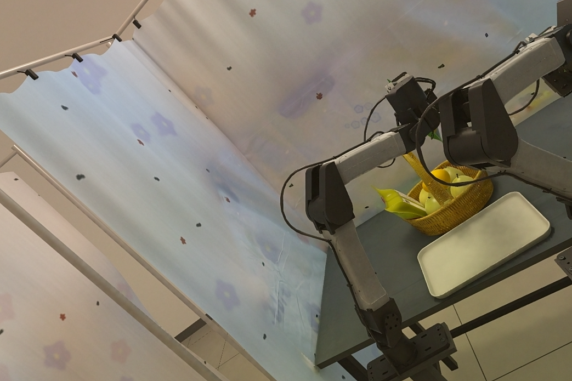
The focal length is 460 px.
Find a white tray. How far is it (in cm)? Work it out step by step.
Pixel: (498, 240)
Opposite edges: (424, 276), (536, 209)
Size in the image = √((536 - 424)² + (276 - 209)²) = 131 px
Actual size ≈ 30.6 cm
Distance from the camera = focal length × actual size / size in the image = 460 × 30.6 / 131 = 107.5 cm
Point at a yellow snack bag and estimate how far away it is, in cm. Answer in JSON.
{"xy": [414, 210], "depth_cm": 128.2}
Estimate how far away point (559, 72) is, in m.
0.906
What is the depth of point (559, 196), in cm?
79.3
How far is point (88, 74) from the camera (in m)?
1.256
